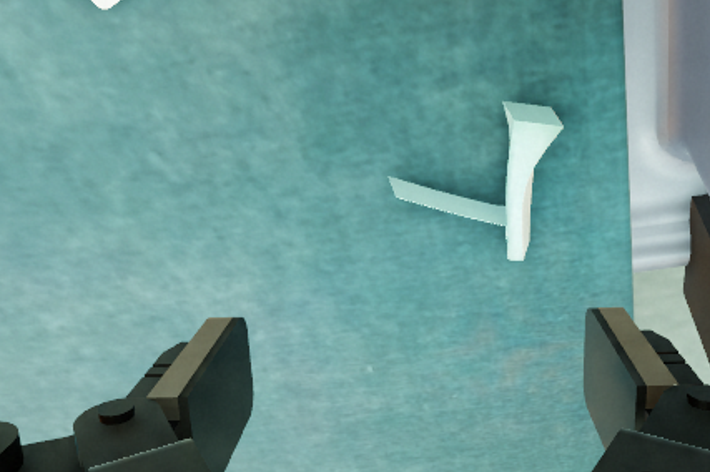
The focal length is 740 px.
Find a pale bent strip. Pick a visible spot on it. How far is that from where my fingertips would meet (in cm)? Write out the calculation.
Where the fingertips would meet: pixel (416, 353), depth ≈ 15.5 cm
Pale bent strip: pixel (423, 195), depth ≈ 33.8 cm
Forward = object depth - fingertip depth = 33.8 - 15.5 = 18.3 cm
Right of the fingertips ≈ 0.1 cm
Down from the fingertips ≈ -4.4 cm
Total distance = sqrt(forward^2 + right^2 + down^2) = sqrt(18.3^2 + 0.1^2 + (-4.4)^2) = 18.8 cm
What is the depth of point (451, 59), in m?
0.303
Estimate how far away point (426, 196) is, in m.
0.338
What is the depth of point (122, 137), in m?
0.329
